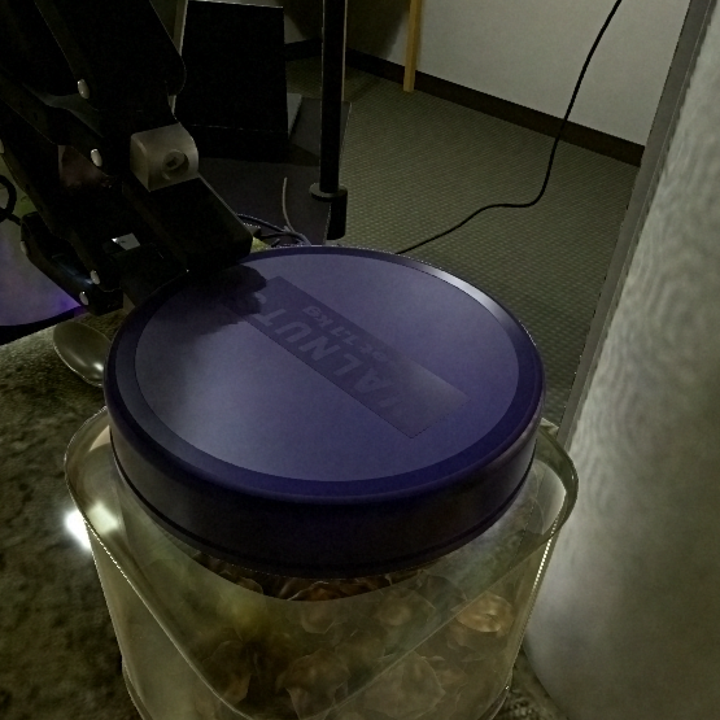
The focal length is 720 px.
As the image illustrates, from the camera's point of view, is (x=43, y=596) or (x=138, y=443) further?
(x=43, y=596)

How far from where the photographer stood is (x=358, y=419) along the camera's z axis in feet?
0.550

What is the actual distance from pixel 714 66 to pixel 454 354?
0.094 m

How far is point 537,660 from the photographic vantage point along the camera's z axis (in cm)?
29.8

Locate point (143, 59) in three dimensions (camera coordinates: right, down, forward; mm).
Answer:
(-59, -82, 204)

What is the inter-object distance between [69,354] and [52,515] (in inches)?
4.79

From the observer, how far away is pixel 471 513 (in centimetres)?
16.2

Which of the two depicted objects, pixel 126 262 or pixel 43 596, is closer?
pixel 126 262

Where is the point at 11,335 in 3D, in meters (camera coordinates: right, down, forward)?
(-0.398, -0.027, 0.840)

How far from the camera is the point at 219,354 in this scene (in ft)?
0.606

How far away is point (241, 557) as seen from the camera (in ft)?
0.514

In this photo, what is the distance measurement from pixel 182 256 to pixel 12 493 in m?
0.229

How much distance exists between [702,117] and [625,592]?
0.149 metres

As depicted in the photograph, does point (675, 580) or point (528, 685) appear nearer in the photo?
point (675, 580)

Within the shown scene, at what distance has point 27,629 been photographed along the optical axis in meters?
0.309

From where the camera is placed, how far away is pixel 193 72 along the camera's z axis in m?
1.318

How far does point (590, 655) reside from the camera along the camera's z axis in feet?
0.860
